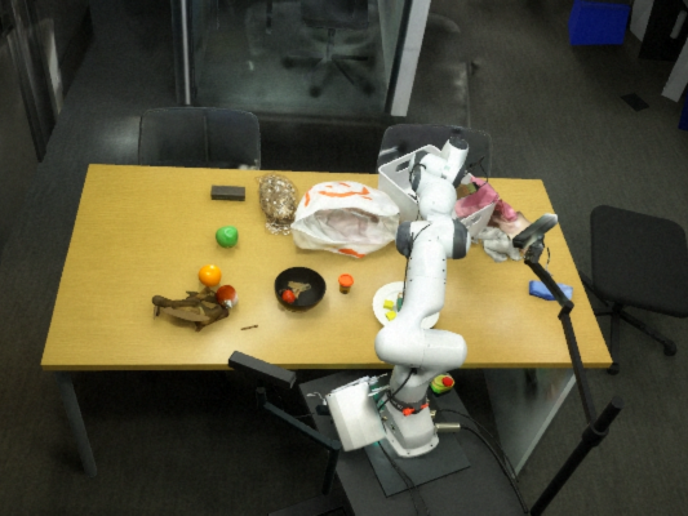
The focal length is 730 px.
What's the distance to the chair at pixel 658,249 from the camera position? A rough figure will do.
3.3 metres
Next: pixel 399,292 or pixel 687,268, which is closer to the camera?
pixel 399,292
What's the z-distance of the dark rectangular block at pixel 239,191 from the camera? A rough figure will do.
2.7 metres
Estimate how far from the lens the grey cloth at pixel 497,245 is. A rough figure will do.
2.7 metres
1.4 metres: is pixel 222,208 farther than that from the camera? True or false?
true
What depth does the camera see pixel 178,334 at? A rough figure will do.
2.3 metres
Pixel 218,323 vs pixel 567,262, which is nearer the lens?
pixel 218,323
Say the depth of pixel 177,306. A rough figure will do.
2.3 metres
